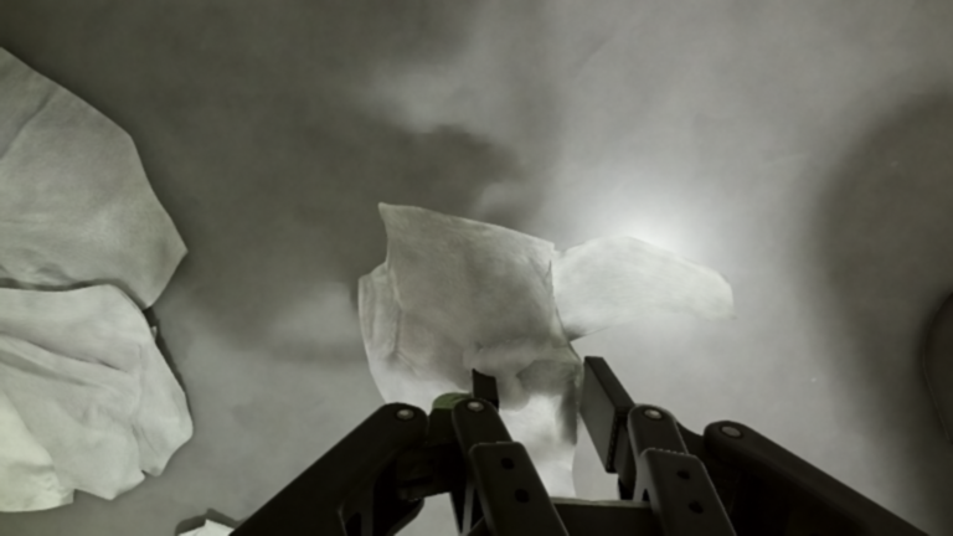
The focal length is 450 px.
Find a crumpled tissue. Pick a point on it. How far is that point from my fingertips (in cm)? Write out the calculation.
Where the fingertips would meet: pixel (535, 377), depth ≈ 16.8 cm
Crumpled tissue: pixel (70, 381), depth ≈ 27.2 cm
Ahead = object depth − fingertip depth = 27.2 − 16.8 = 10.4 cm
Right of the fingertips ≈ -26.6 cm
Down from the fingertips ≈ 2.8 cm
Straight-line distance = √(ahead² + right² + down²) = √(10.4² + (-26.6)² + 2.8²) = 28.7 cm
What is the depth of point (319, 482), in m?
0.089
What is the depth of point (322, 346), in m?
0.284
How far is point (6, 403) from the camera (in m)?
0.279
